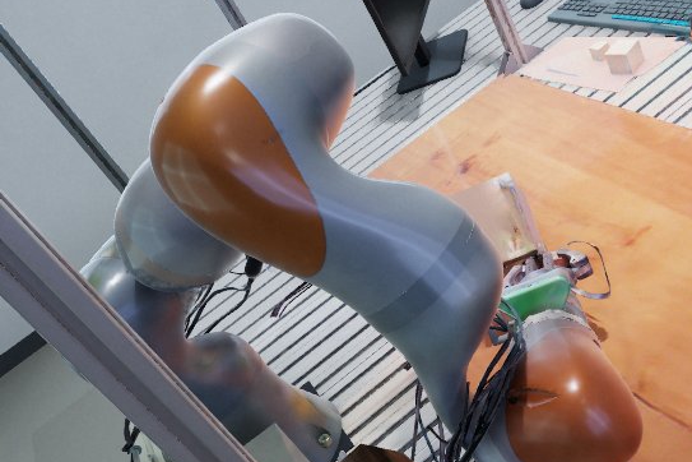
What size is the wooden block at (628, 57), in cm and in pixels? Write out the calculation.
Real size ≈ 7.3 cm
Opposite edges: (605, 57), (643, 57)
Size in pixels = 643 − 605 = 38 px
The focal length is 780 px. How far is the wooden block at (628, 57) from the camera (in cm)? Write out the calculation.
Distance from the camera = focal length × real size / size in pixels = 780 × 7.3 / 38 = 149.8 cm
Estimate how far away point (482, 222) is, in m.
1.088
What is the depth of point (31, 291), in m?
0.385
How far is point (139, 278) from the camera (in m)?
0.799
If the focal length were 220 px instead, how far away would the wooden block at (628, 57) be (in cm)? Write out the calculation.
Distance from the camera = focal length × real size / size in pixels = 220 × 7.3 / 38 = 42.3 cm
